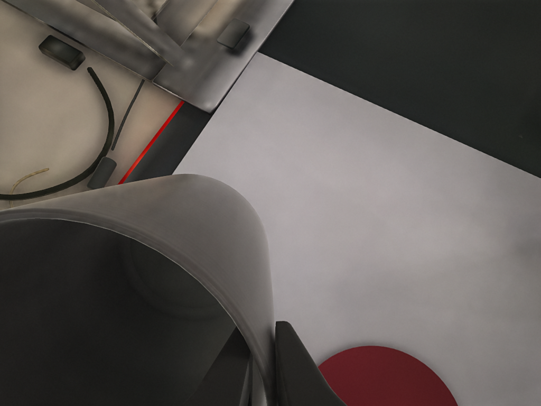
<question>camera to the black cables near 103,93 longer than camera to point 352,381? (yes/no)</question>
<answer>Yes</answer>
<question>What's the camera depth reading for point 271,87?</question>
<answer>32.2 cm</answer>
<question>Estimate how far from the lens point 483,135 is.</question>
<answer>30.3 cm</answer>
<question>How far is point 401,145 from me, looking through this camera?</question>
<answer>30.2 cm</answer>
